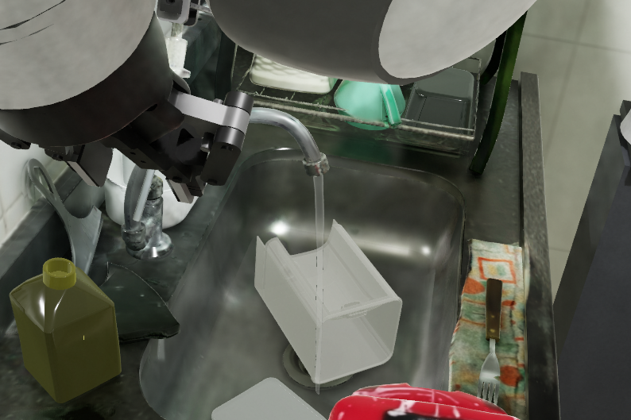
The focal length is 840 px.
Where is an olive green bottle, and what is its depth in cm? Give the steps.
Pixel: (73, 321)
Opposite edges: (20, 338), (115, 318)
Size in pixels = √((115 - 20)² + (338 - 318)²) = 97 px
Real size ≈ 9.2 cm
Depth = focal length × real size / size in pixels = 840 × 9.2 / 97 = 79.7 cm
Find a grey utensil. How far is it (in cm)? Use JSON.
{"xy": [82, 250], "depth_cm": 93.8}
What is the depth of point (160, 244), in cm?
98.4
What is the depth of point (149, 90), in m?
0.321
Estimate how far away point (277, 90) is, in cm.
136.2
